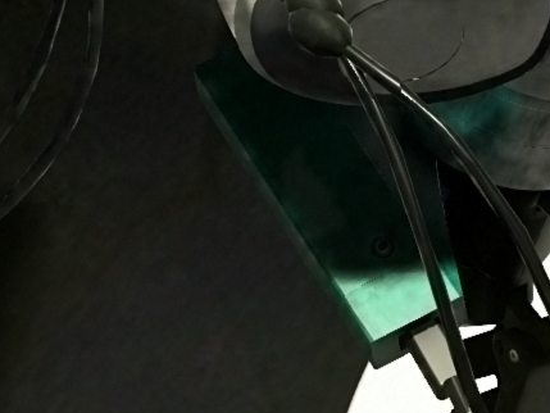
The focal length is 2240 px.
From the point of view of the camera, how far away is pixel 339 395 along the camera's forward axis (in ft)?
8.74

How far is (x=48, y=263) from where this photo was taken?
9.166 feet

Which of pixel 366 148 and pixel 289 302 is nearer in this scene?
pixel 366 148

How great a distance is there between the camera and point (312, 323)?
2726mm

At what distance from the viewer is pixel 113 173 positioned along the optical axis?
2873 millimetres

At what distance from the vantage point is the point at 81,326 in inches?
107.73

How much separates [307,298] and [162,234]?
0.682ft

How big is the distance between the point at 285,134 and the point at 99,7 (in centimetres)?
11.6

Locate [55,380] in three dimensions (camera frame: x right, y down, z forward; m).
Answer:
(-0.264, 0.209, 2.692)

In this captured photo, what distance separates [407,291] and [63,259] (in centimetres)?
207.0

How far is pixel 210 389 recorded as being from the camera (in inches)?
105.35

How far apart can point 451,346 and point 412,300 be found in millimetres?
131

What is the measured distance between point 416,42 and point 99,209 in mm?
2172

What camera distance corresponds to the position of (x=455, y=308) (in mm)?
752

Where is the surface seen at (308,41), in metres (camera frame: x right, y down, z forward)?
(0.009, -0.046, 0.620)

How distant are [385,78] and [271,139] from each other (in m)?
0.18

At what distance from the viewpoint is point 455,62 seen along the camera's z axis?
2.286 feet

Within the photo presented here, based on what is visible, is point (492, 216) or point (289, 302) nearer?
point (492, 216)

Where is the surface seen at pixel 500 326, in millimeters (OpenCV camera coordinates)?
(89, 47, 887)

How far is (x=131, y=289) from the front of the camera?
2.77m
